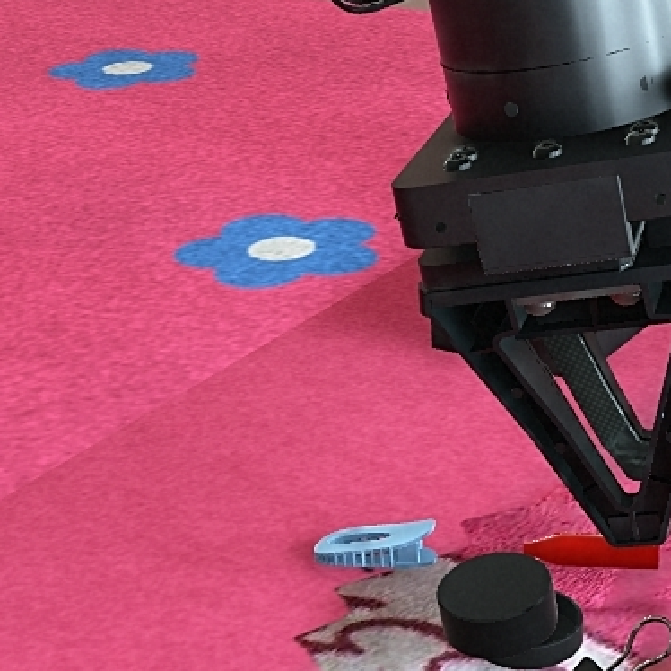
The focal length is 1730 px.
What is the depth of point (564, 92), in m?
0.356
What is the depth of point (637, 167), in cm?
33.6
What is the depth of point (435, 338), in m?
0.655
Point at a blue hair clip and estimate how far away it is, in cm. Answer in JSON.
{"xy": [406, 539], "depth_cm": 50.7}
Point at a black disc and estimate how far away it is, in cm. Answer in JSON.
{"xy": [481, 603], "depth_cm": 45.7}
